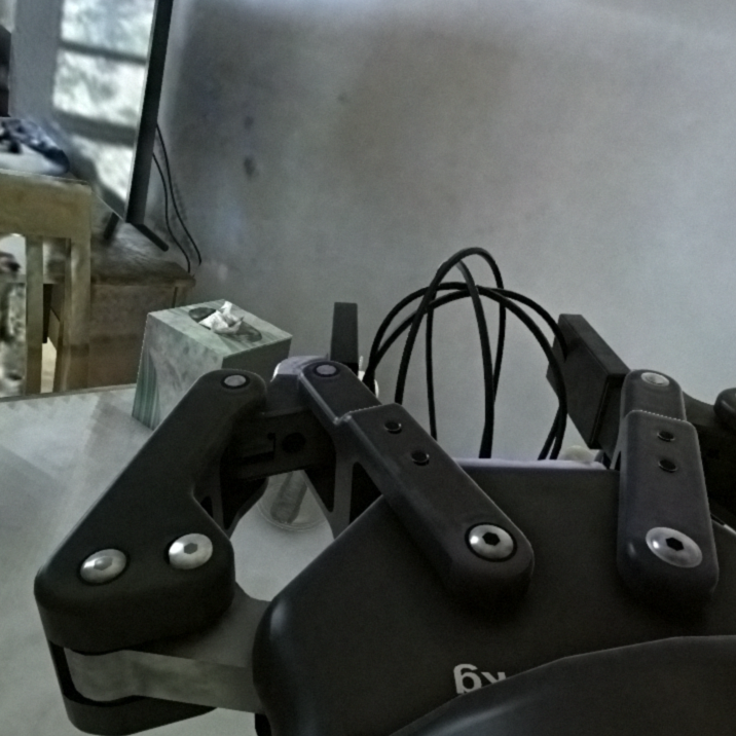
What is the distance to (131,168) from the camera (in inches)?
41.93

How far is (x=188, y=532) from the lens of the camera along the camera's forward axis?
0.265 feet

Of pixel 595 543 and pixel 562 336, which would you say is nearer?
pixel 595 543

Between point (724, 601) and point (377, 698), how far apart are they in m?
0.049

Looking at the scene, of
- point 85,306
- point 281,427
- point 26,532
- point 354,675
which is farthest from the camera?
point 85,306

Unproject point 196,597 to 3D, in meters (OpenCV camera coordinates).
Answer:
(-0.021, 0.029, 0.074)

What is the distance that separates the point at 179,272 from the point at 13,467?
2.559 ft

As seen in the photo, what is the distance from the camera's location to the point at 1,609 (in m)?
0.422

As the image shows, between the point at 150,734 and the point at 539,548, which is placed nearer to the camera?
the point at 539,548

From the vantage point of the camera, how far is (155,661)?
0.075 metres

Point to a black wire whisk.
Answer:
[561, 420]

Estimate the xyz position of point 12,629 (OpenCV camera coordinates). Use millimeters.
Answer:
(-242, 177, 411)

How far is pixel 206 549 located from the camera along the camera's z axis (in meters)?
0.077

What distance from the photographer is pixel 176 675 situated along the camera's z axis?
3.00 inches

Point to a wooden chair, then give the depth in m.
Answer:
(4, 206), 0.910 m

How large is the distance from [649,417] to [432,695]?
65 millimetres

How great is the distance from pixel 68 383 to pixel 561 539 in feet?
3.685

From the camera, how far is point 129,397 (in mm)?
694

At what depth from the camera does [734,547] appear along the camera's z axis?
3.41 inches
